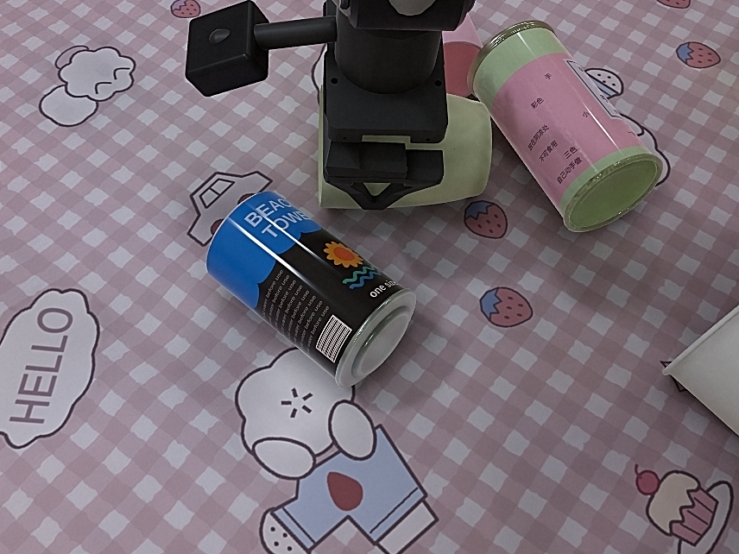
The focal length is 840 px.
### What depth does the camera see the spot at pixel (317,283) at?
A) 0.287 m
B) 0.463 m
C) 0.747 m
B

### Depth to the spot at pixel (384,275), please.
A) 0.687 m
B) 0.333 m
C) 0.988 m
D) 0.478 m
D

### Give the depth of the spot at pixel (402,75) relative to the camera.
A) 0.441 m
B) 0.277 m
A

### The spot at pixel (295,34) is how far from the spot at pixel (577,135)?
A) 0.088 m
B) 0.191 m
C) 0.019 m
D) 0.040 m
B

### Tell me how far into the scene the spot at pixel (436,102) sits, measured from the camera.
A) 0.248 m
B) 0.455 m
B

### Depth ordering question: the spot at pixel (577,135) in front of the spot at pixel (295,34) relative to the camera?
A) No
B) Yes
A

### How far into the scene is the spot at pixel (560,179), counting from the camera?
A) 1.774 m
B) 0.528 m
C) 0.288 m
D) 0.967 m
B

